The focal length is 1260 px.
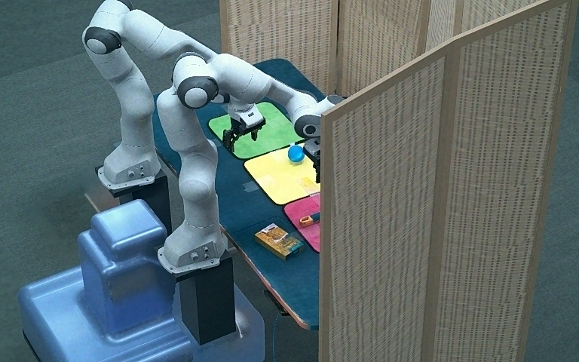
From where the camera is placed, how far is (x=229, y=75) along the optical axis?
12.242ft

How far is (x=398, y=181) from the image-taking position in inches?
139.54

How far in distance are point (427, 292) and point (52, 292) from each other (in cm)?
142.1

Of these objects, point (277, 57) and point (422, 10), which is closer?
point (422, 10)

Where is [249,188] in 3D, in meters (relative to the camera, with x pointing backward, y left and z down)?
(-4.442, 0.140, 0.028)

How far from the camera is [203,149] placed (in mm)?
3929

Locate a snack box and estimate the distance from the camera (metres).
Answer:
(274, 243), 4.174 metres

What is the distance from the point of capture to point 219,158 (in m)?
4.581

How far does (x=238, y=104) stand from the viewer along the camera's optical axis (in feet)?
13.494

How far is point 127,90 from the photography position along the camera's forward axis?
423.2cm

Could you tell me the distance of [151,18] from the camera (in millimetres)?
3996

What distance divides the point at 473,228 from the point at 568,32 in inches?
26.53

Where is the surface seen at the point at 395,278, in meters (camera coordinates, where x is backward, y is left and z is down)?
(-3.788, -0.319, 0.294)

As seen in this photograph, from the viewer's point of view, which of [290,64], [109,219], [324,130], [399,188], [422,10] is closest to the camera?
[324,130]

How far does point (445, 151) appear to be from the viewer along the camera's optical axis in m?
3.641

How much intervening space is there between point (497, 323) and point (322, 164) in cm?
132.6

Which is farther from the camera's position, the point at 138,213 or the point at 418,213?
the point at 138,213

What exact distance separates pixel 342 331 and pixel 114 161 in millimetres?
1167
